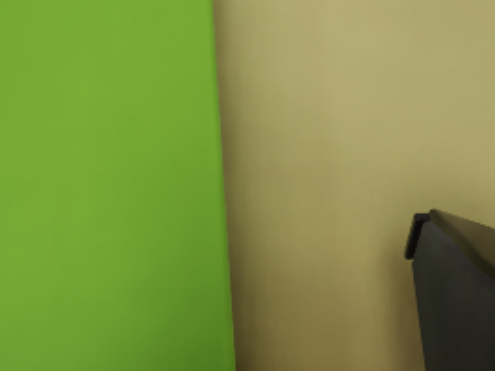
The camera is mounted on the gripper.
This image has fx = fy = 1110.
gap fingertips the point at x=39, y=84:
1.9 cm
